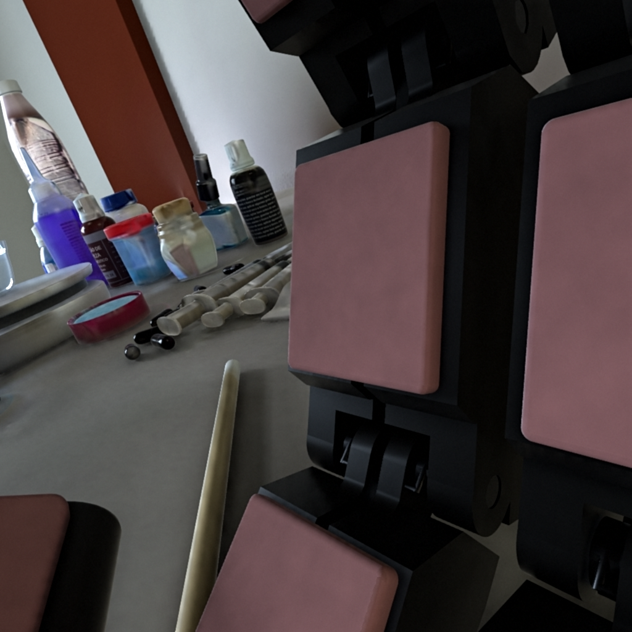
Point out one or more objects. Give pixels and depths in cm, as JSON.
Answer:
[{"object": "thin tan stick", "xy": [212, 502], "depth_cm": 9.9}, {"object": "small clear jar", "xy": [187, 236], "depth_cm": 35.8}, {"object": "black bottle", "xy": [247, 188], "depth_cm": 38.6}]

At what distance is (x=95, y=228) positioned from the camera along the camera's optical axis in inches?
16.88

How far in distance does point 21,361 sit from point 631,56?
336 mm

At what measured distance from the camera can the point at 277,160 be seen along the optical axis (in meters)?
1.215

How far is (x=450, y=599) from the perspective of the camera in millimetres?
49

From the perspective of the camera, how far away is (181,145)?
1.317 m

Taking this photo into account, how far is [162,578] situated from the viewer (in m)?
0.091

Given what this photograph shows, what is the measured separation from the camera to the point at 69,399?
203mm

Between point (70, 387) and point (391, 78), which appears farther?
point (70, 387)

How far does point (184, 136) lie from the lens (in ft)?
4.355

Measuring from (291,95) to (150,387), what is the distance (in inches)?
42.93

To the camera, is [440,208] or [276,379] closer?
[440,208]

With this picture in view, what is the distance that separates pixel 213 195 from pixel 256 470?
372 mm

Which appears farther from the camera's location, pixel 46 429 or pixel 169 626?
pixel 46 429

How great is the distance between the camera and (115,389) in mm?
196

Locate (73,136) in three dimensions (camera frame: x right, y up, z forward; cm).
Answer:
(-88.7, 65.9, 160.5)

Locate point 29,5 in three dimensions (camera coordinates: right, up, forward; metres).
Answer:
(-0.877, 0.949, 1.341)

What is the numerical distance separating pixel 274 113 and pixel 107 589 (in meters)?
1.233
